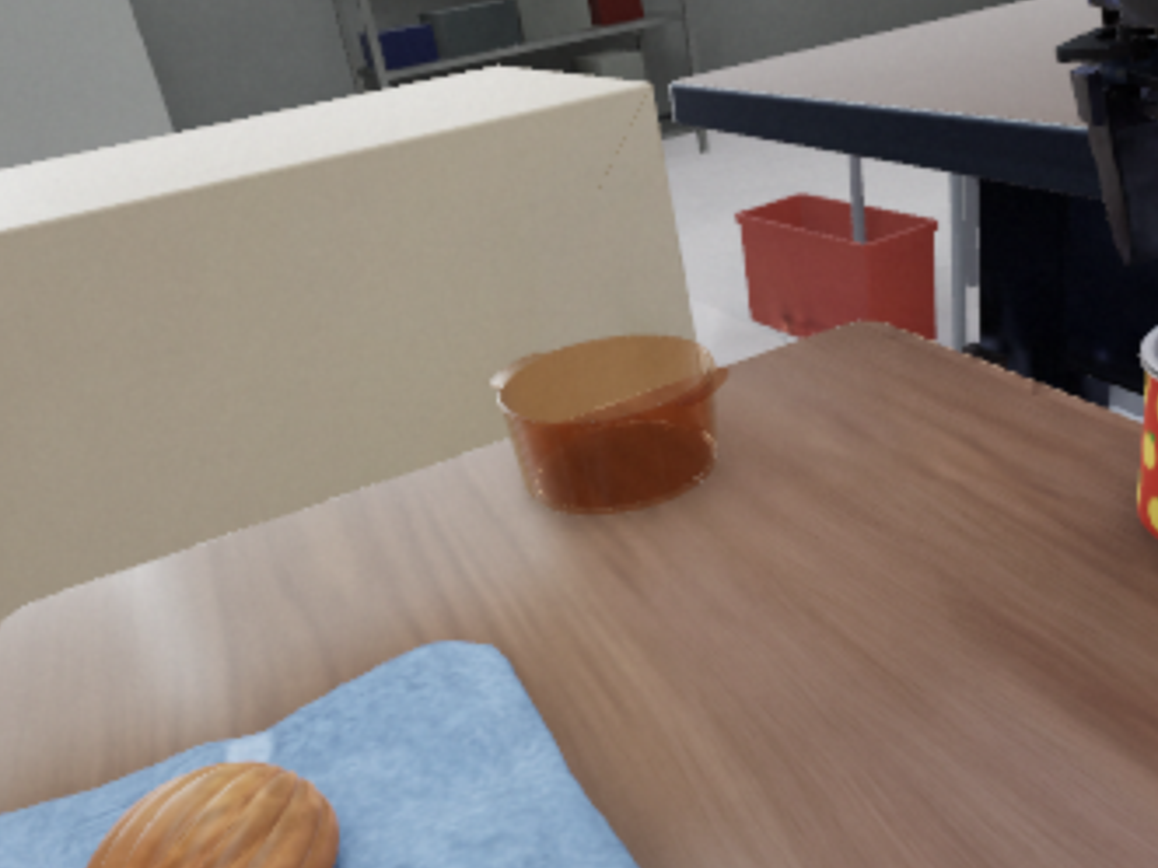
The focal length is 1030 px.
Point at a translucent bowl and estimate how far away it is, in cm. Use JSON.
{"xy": [624, 442], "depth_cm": 36.3}
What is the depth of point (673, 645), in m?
0.307
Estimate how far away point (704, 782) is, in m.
0.256
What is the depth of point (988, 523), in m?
0.339
